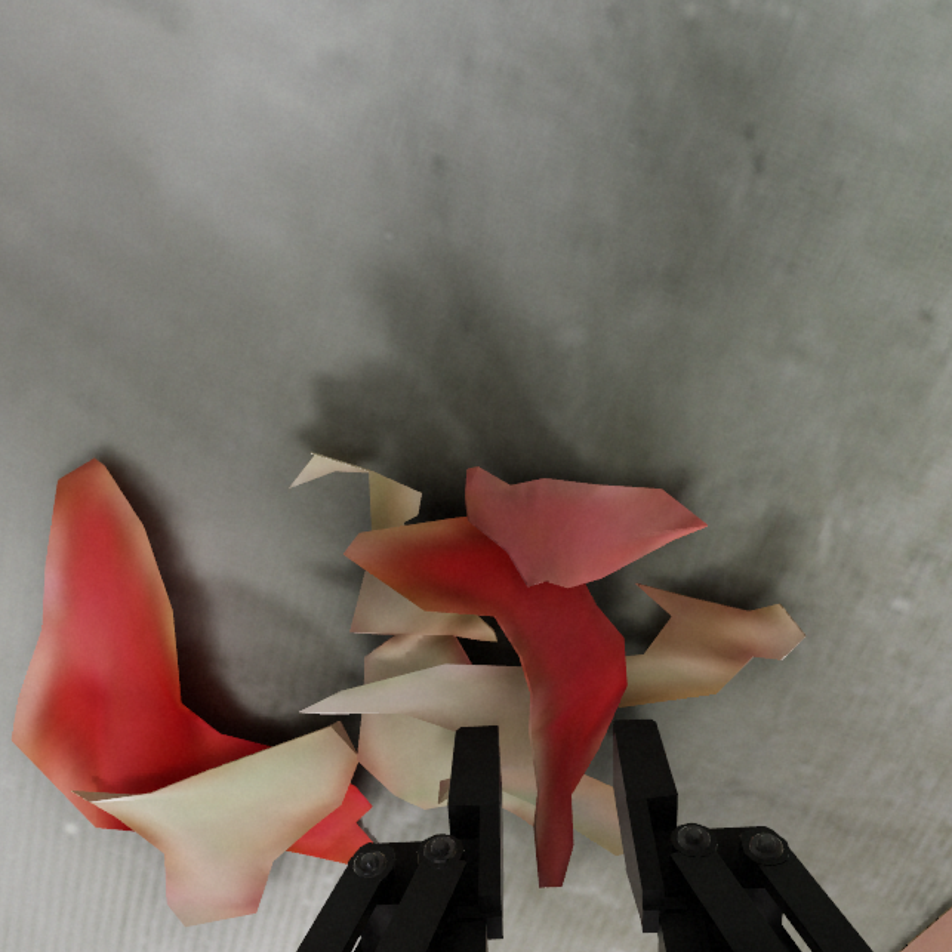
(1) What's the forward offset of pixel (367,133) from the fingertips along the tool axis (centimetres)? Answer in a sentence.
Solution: For the fingertips to be even with pixel (367,133), the arm must advance 2.3 cm.
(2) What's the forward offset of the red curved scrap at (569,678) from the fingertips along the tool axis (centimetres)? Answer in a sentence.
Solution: For the fingertips to be even with the red curved scrap at (569,678), the arm must advance 0.5 cm.
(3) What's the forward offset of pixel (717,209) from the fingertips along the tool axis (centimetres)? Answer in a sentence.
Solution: For the fingertips to be even with pixel (717,209), the arm must advance 2.3 cm.
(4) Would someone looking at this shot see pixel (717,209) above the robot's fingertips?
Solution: Yes.
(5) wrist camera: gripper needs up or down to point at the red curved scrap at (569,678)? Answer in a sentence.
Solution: Per the wrist feed, pointing the jaws at the red curved scrap at (569,678) needs a move up.
